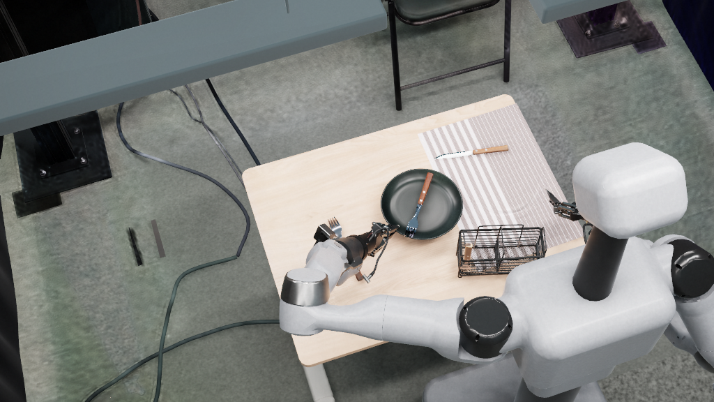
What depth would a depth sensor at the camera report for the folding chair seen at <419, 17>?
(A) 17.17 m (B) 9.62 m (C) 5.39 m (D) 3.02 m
D
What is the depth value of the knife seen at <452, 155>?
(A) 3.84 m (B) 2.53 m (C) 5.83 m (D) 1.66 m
B
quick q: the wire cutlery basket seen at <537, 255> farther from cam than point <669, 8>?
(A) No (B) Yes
A
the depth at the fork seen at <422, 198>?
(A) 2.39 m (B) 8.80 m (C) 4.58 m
A
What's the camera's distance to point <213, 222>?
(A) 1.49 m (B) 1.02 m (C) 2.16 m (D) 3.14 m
D
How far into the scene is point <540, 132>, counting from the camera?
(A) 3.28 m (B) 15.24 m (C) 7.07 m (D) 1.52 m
A
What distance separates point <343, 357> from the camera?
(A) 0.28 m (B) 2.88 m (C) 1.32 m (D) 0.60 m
B
